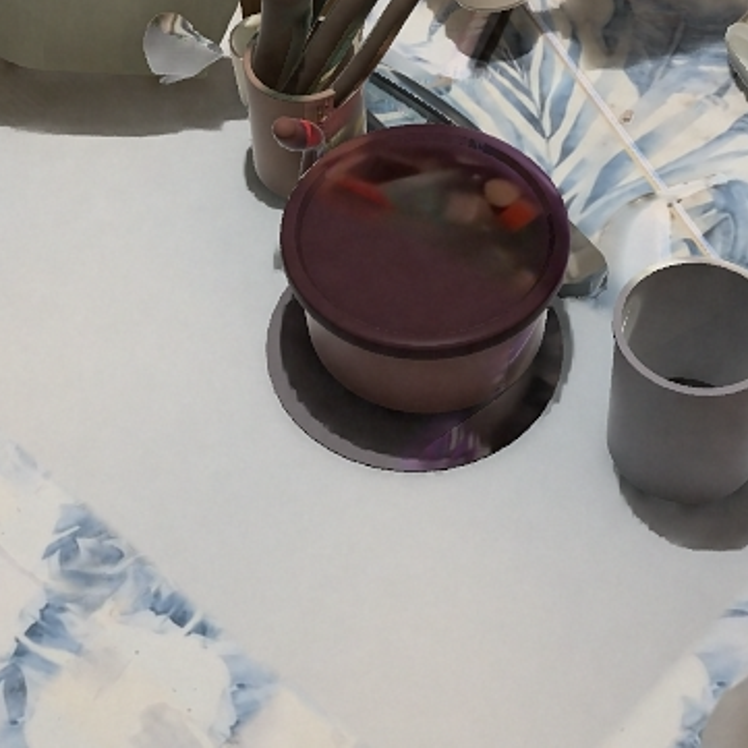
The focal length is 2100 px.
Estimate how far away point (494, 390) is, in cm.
109.7
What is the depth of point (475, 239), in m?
1.08
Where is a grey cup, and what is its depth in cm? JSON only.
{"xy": [713, 326], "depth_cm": 105.9}
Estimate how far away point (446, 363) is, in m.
1.06
